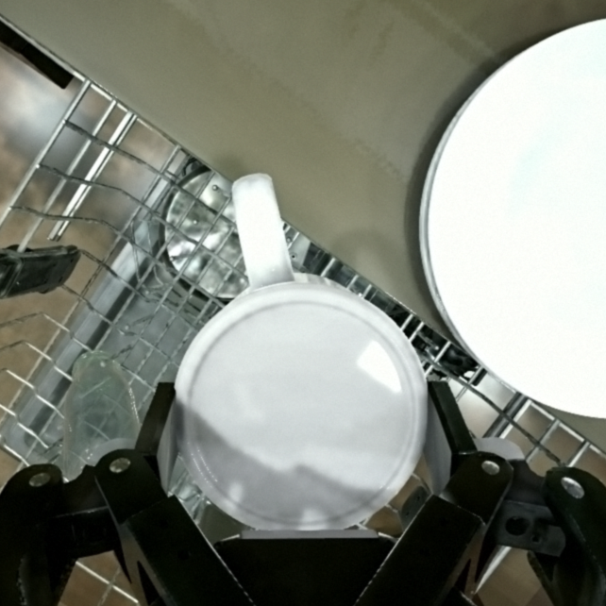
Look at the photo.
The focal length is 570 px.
**Question:** What's the depth of the dishwasher rack located at (10, 279) in this frame? Measure in mm. Leave out the unit.
**Answer:** 504

**Question:** What's the z-distance of the spot at (292, 92) from the camera? Measure in mm. Leave out the unit.
**Answer:** 315

**Question:** camera to the white mug located at (314, 373) longer than camera to the spot at (330, 148)? Return a boolean.
**Answer:** false

